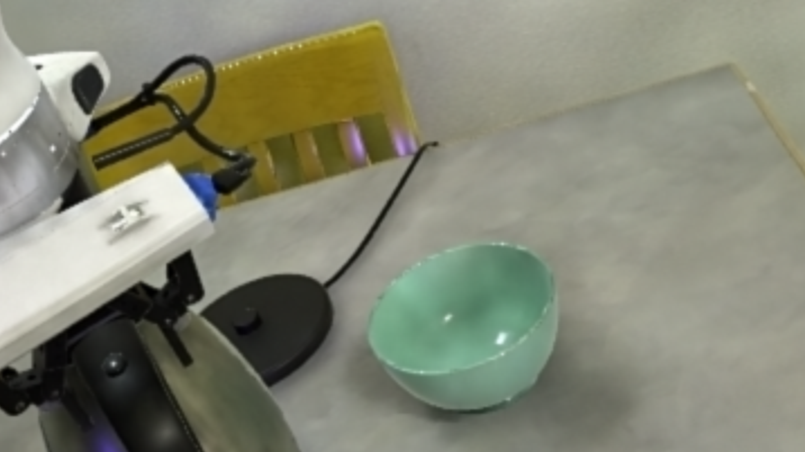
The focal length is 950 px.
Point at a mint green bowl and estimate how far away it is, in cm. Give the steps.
Location: (450, 306)
Edges: (366, 328), (557, 328)
Size in pixels = 557 - 366 = 191 px
True size ≈ 14.8 cm
Distance from the camera = focal length · true size / size in pixels = 950 · 14.8 / 191 = 73.6 cm
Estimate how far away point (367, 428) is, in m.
0.75
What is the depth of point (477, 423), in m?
0.71
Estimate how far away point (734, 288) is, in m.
0.73
